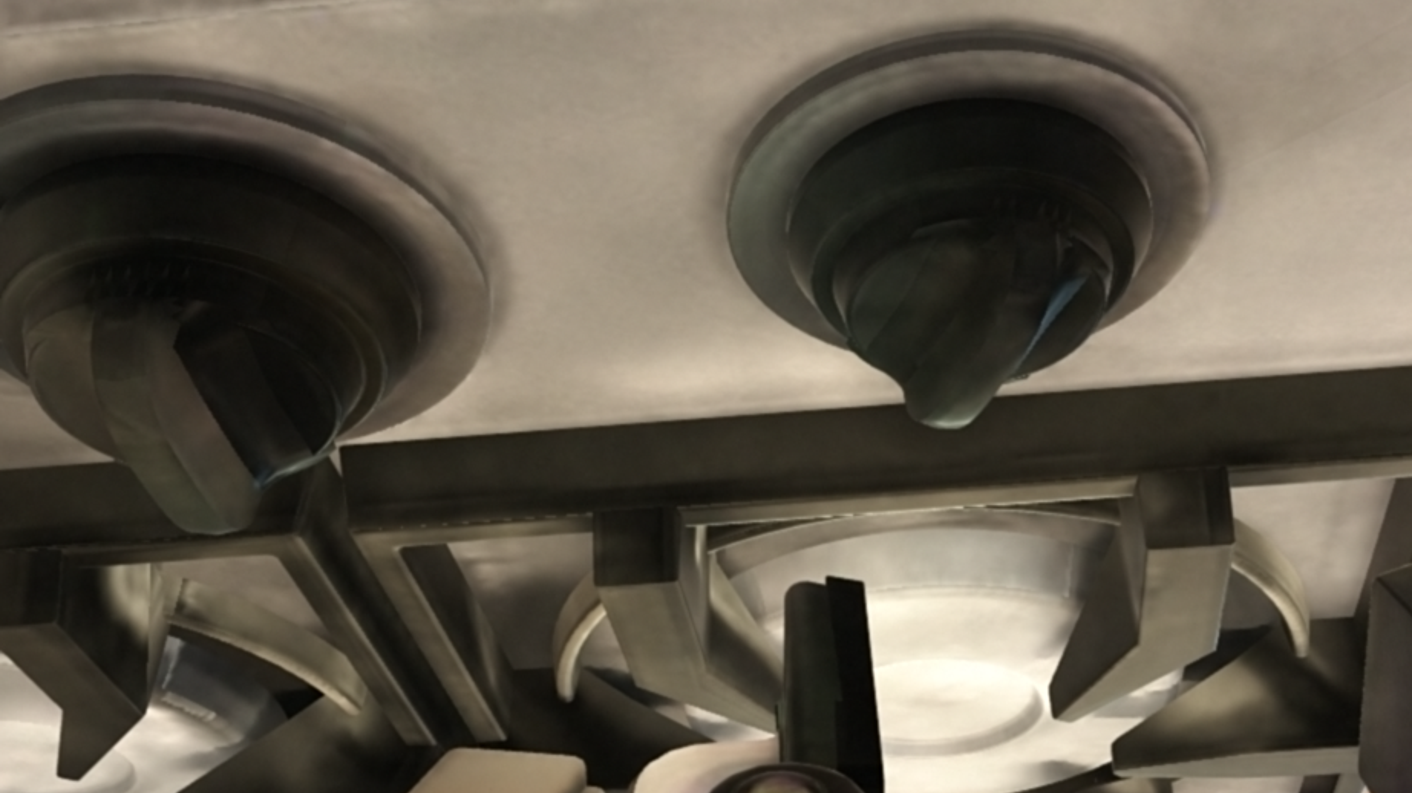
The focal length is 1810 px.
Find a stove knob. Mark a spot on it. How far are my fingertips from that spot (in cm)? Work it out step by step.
Where the fingertips would meet: at (1110, 647), depth ≈ 17.1 cm
Stove knob: at (960, 231), depth ≈ 16.8 cm
Forward = object depth - fingertip depth = 16.8 - 17.1 = -0.3 cm
Right of the fingertips ≈ -1.4 cm
Down from the fingertips ≈ -3.9 cm
Straight-line distance = √(forward² + right² + down²) = √((-0.3)² + (-1.4)² + (-3.9)²) = 4.2 cm
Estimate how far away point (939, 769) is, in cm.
28.5
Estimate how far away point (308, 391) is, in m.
0.183
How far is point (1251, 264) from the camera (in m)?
0.195
